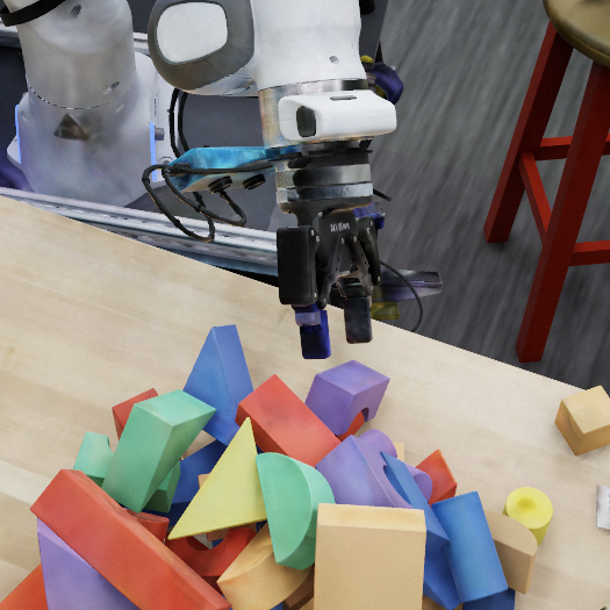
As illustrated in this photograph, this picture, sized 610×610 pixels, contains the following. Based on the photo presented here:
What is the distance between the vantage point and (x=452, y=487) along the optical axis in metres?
1.104

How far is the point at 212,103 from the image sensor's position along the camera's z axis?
162.3 cm

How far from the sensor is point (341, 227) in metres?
1.149

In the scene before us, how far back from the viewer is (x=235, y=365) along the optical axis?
44.22 inches

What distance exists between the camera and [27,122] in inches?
58.27

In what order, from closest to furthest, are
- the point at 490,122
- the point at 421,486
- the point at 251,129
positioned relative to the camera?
the point at 421,486 → the point at 251,129 → the point at 490,122

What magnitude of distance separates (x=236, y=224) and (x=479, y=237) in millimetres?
1614

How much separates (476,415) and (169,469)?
0.925ft

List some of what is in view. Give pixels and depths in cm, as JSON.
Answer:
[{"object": "blue block", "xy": [481, 569], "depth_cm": 104.5}, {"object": "purple block", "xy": [331, 396], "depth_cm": 113.1}, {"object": "red block", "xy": [162, 602], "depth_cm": 99.0}, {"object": "yellow block", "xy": [221, 496], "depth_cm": 102.9}, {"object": "light orange block", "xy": [372, 549], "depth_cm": 96.8}]

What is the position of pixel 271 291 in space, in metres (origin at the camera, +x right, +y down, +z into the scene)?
(-0.030, -0.012, 1.285)

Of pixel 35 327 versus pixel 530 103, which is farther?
pixel 530 103

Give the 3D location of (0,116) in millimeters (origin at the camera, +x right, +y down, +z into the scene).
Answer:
(-339, -210, 1596)

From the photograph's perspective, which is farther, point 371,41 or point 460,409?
point 371,41

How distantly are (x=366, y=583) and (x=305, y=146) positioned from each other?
34.6 cm

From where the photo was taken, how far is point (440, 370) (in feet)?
4.056

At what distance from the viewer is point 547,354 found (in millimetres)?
2459

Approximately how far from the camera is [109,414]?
1.198m

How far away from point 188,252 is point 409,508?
0.535 metres
